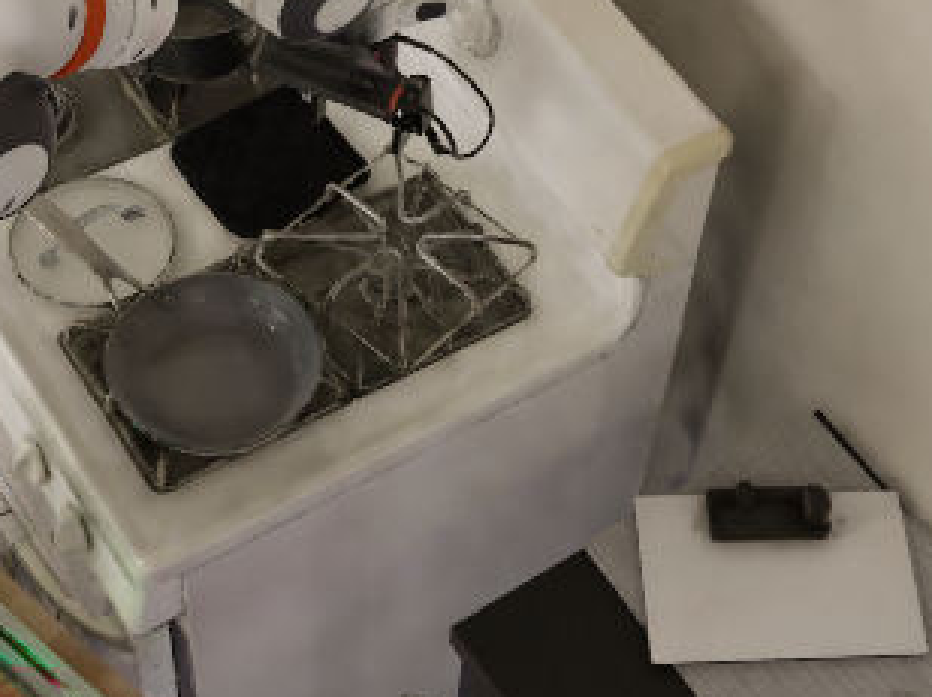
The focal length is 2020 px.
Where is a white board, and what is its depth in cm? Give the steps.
Pixel: (840, 595)
Edges: (642, 575), (910, 565)
Size in pixels = sqrt((910 - 642)^2 + (575 - 565)^2) = 268 px
Physical size: about 29.6 cm
Depth = focal length * physical size / size in pixels = 2020 * 29.6 / 268 = 223.1 cm
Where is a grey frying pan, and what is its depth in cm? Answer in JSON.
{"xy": [209, 354], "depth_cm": 201.8}
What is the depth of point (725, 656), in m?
2.119
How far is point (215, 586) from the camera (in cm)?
199.9
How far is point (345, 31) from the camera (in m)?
1.885
